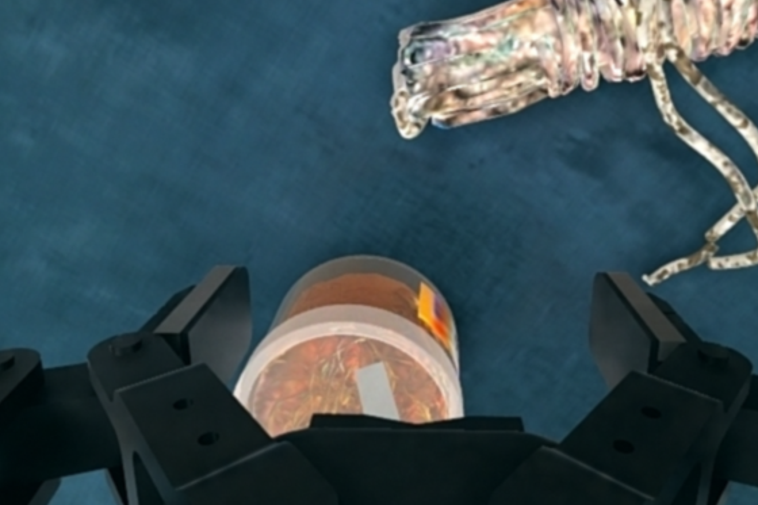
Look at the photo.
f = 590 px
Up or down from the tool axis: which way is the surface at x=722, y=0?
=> Up.
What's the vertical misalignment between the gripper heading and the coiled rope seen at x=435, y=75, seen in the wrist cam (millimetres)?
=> 52 millimetres up.
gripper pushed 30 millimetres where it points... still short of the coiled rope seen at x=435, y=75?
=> Yes.
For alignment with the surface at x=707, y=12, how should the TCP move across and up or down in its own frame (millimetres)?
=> 95 millimetres right / 73 millimetres up.
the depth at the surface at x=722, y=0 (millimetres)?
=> 198 millimetres.
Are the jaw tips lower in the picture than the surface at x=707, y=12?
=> Yes.
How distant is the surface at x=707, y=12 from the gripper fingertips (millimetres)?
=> 137 millimetres.
